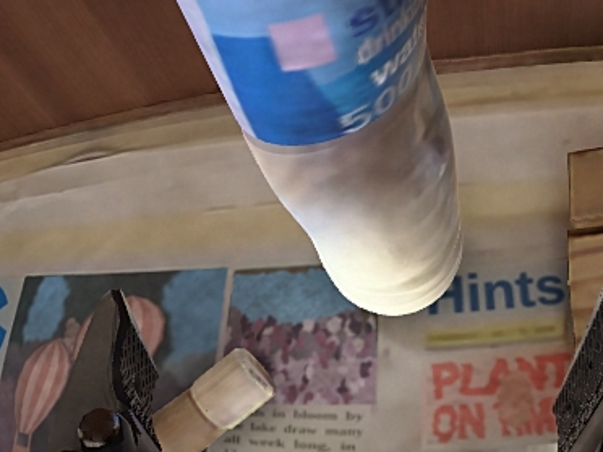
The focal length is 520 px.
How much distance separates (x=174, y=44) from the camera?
27.5 cm

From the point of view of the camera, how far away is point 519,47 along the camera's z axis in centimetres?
25.3

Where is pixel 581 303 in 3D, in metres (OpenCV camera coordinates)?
(0.109, 0.032, 0.181)

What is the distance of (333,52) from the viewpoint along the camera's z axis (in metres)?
0.091

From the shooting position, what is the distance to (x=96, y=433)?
0.079 meters

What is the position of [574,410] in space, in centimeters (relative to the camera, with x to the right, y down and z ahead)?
(6.4, 4.5, 10.7)

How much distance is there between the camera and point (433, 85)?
14.0 centimetres

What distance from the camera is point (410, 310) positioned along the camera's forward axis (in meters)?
0.200

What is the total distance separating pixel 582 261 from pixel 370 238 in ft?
0.297

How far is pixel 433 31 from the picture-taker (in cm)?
25.2

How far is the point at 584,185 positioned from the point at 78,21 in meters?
0.270

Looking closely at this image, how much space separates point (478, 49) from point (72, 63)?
0.795 ft

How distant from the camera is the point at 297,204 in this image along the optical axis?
0.488ft
